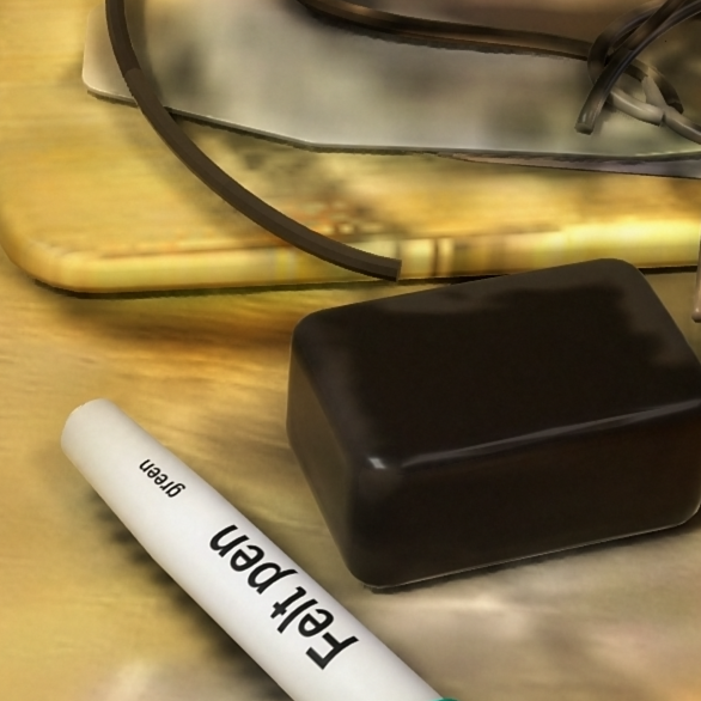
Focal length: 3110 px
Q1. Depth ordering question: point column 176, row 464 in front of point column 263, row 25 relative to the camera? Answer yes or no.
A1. Yes.

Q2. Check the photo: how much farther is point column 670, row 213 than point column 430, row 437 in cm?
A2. 7.9

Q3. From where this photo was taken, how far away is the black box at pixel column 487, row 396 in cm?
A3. 47.3

